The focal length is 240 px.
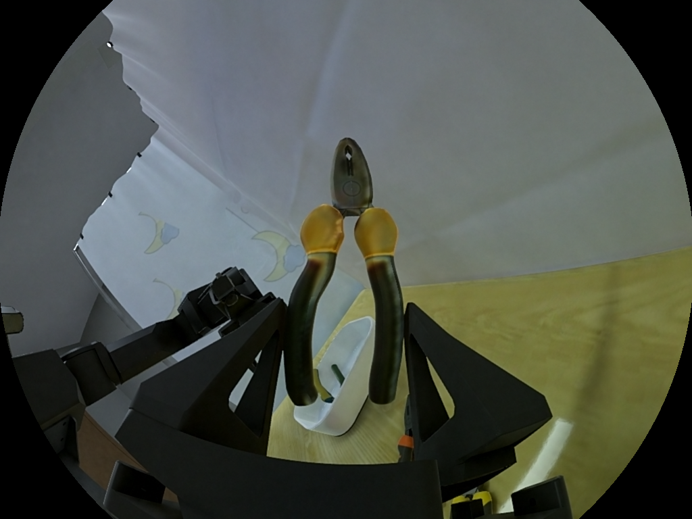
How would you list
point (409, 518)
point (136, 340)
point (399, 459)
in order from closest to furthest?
point (409, 518)
point (399, 459)
point (136, 340)

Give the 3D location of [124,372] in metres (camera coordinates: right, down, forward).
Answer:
(-0.442, 0.225, 0.293)

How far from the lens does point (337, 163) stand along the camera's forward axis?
12.6 cm

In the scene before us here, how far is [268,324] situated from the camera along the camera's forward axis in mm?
87

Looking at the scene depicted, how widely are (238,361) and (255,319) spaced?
0.076 feet

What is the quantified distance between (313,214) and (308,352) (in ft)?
0.22

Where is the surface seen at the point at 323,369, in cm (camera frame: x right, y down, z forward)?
(-5.1, 24.7, 49.7)

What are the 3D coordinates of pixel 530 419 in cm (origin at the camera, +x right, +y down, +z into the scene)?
(4.1, 3.5, 3.3)

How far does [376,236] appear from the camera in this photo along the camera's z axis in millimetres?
114

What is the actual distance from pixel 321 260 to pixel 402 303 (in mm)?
42

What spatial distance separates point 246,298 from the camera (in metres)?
0.31

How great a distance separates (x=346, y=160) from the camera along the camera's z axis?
0.13m

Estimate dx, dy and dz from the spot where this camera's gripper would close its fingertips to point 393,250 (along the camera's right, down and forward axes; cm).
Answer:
(2.4, -2.9, 0.3)

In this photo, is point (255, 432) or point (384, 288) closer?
point (255, 432)

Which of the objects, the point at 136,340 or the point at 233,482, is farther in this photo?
the point at 136,340

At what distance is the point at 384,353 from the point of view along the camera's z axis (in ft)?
0.33

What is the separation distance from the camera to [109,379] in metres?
0.26

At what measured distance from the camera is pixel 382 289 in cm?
10.7

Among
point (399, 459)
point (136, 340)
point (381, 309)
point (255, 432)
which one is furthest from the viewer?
point (136, 340)

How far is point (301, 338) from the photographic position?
102 mm

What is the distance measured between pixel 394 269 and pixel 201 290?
0.54m

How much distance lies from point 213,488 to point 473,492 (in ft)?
0.71

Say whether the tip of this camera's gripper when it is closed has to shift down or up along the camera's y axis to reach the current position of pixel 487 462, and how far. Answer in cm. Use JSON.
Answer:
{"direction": "down", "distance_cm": 3.2}

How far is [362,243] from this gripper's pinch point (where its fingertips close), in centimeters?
3.3

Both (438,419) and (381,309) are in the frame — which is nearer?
(438,419)

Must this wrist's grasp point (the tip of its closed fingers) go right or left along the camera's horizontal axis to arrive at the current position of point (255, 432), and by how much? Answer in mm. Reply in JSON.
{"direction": "left", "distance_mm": 35}

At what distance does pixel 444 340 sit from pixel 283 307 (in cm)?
7.2
